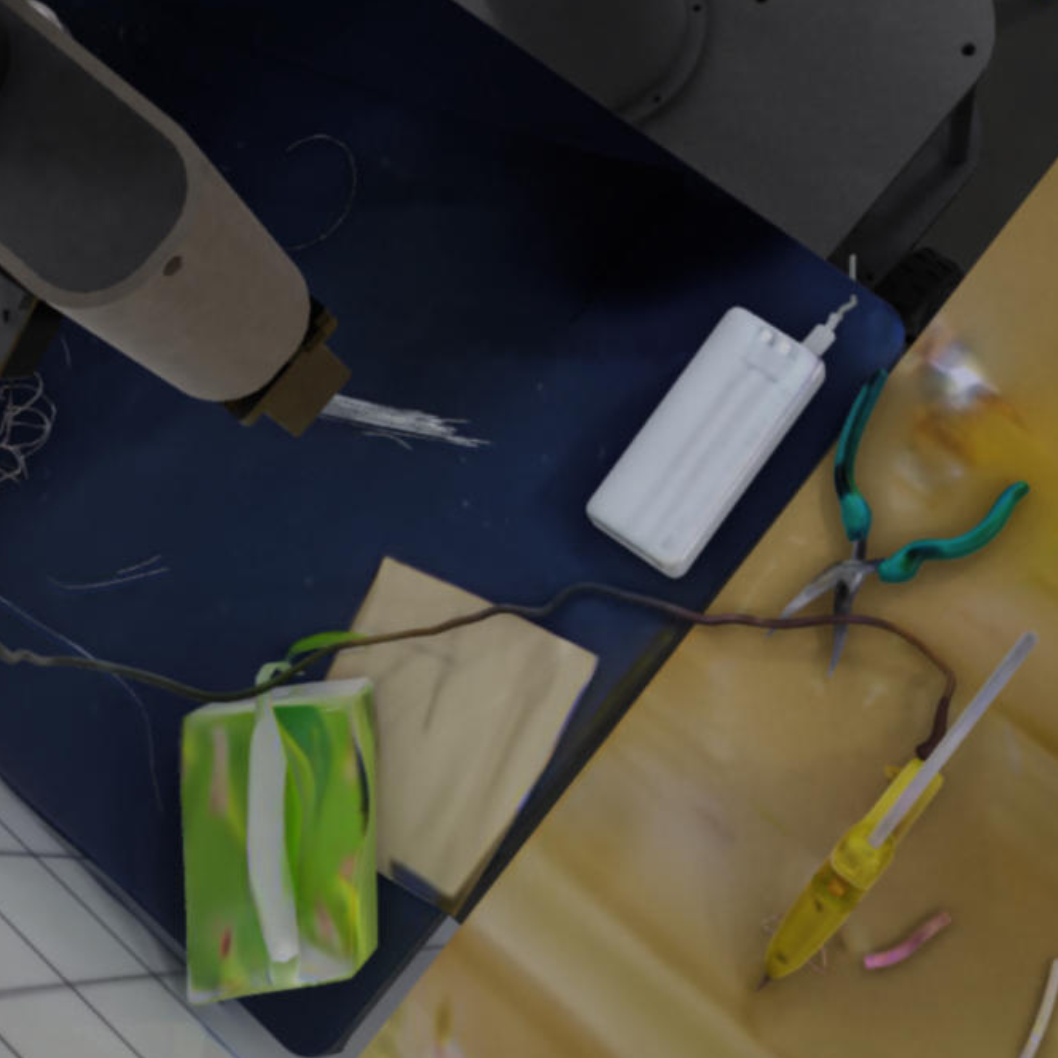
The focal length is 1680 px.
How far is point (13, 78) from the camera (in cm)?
37.6
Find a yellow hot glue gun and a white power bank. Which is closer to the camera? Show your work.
Yellow hot glue gun: at (819, 904), depth ≈ 84.4 cm
White power bank: at (700, 472), depth ≈ 95.3 cm
Depths: 84.4 < 95.3
Closer to the camera: yellow hot glue gun
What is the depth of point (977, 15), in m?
1.404
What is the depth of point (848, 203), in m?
1.389
